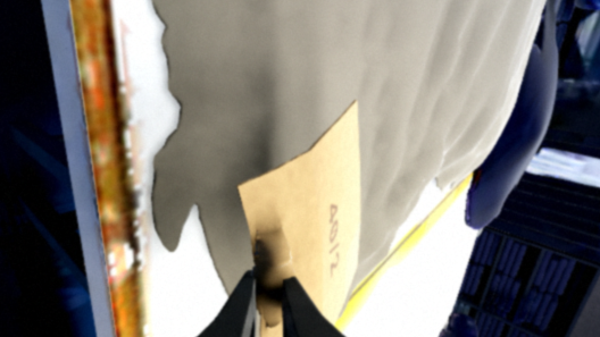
Find how much deeper the point at (28, 1) is than the point at (114, 234) in this image. Report lengths in cm. Answer: 52.4 centimeters.
How much further away from here is the point at (40, 260) than the point at (83, 28) in cm? Answer: 70.8 centimeters.
What's the 3D distance the point at (114, 234) to the point at (167, 40) in cm? Answer: 8.9 centimeters.
I want the one farther from the camera, the point at (23, 278) or the point at (46, 13). Answer: The point at (23, 278).
What's the length of the vector from the point at (83, 28) to the point at (28, 1) in cm? Answer: 82.3 centimeters.
For this image, determine the depth of the point at (167, 40). Report lengths in cm. Answer: 13.2 centimeters.
In the actual world, the point at (23, 278) is how far from the point at (46, 13) in cm? Answer: 99.0 centimeters.
